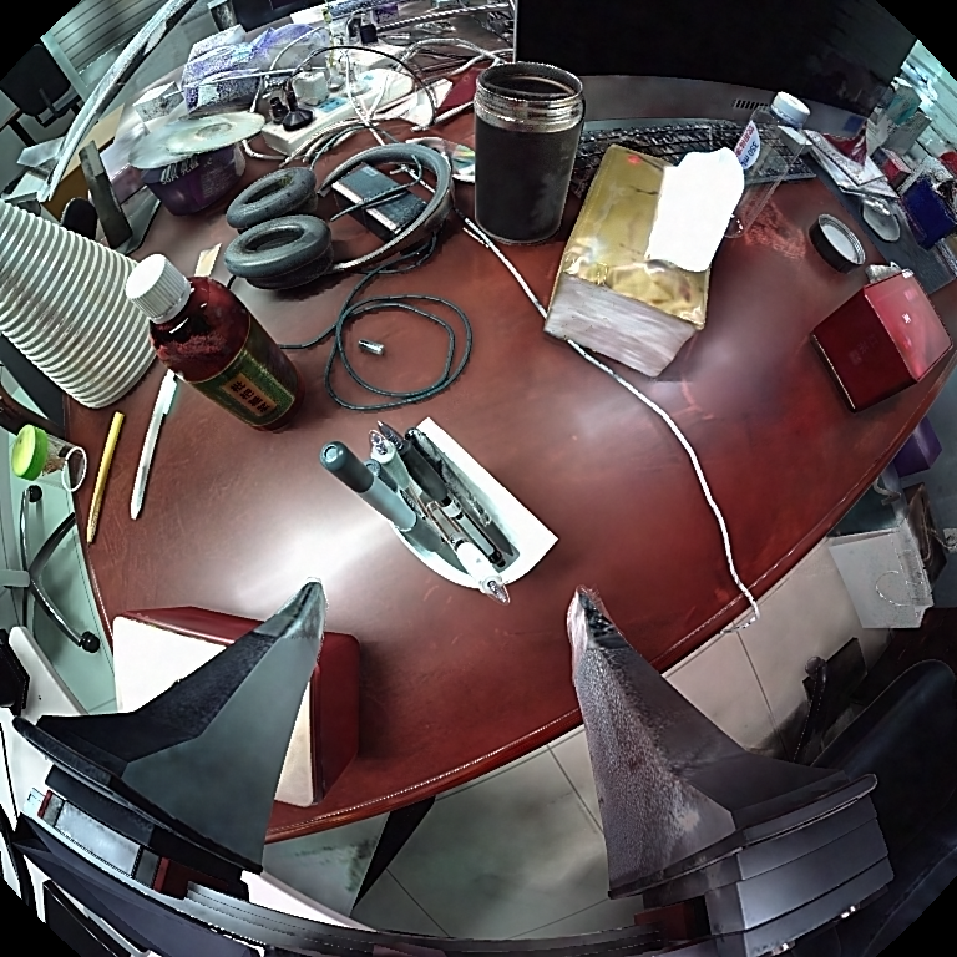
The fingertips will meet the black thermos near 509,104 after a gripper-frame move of 2.6 cm to the right, 19.2 cm up and 22.3 cm forward.
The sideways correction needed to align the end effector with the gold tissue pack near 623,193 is 11.2 cm to the right.
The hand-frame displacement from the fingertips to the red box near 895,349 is 36.3 cm to the right, 6.3 cm up and 18.2 cm forward.
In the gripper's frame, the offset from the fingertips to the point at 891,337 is 35.9 cm to the right, 7.2 cm up and 18.6 cm forward.
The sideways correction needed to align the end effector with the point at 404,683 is 4.4 cm to the left.
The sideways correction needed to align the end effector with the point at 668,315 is 12.8 cm to the right.
